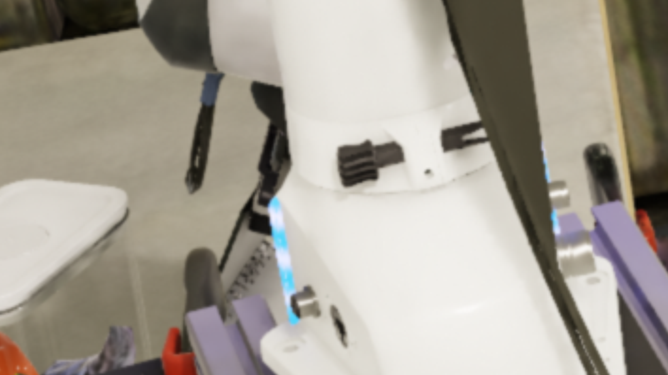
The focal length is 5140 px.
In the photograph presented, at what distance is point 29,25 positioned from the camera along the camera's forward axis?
4.41 meters

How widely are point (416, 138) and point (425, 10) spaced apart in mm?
65

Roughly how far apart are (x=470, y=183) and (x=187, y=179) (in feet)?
2.47

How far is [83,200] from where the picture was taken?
3.41m

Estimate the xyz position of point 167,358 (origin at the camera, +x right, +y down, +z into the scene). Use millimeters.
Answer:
(-91, 94, 2816)

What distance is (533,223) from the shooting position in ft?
8.28

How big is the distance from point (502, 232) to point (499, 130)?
9.2 cm

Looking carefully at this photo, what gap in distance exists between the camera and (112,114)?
393.1 centimetres

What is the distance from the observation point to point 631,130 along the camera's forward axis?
4493 millimetres

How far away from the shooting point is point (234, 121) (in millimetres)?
3877

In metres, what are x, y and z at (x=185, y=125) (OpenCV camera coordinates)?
(-0.112, -0.047, 3.887)

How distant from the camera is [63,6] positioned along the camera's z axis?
4.42 m

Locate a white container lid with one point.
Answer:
[8, 259]

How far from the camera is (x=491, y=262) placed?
257.7 cm
